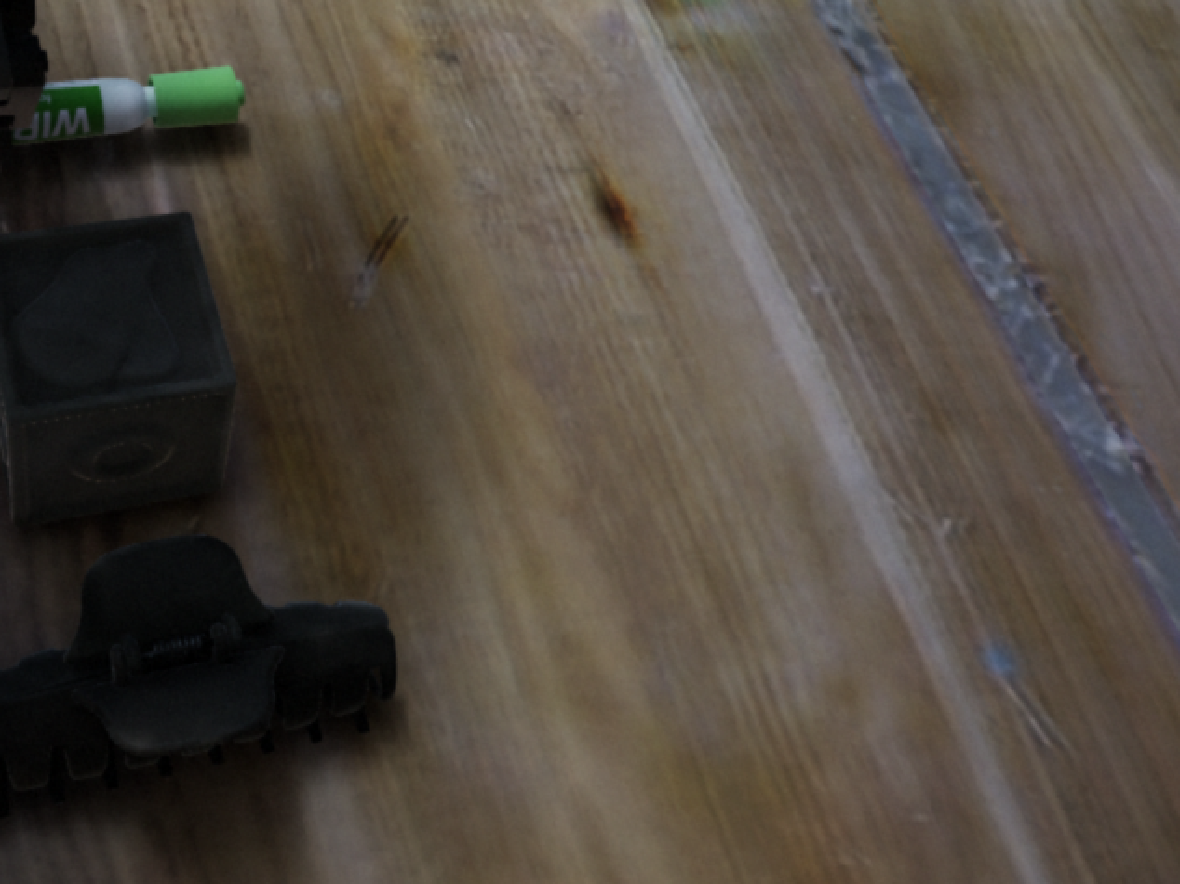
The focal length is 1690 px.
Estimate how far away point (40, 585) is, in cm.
42.0
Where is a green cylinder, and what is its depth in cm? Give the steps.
Position in the image: (183, 93)
Edges: (156, 102), (243, 92)
Apparent size = sqrt((243 - 156)^2 + (102 - 92)^2) = 88 px
Actual size: about 2.7 cm
Depth = focal length * actual size / apparent size = 1690 * 2.7 / 88 = 51.9 cm
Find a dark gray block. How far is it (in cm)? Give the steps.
Position in the image: (69, 350)
Edges: (82, 223), (134, 506)
Apparent size = sqrt((134 - 82)^2 + (506 - 223)^2) = 288 px
Actual size: about 7.4 cm
Depth = focal length * actual size / apparent size = 1690 * 7.4 / 288 = 43.4 cm
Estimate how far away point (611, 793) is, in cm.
42.2
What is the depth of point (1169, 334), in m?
0.55
